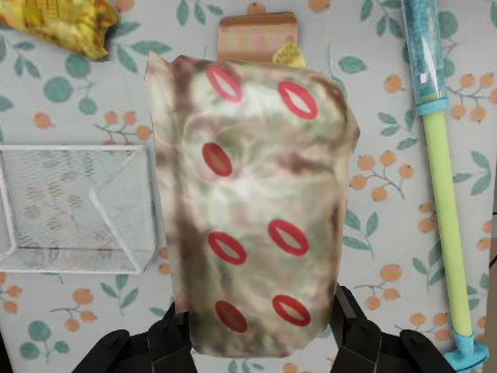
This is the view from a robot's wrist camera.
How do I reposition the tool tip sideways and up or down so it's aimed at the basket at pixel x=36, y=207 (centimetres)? 31.0 centimeters left and 1.8 centimeters up.
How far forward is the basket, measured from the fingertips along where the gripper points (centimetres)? 14.5 centimeters or so.
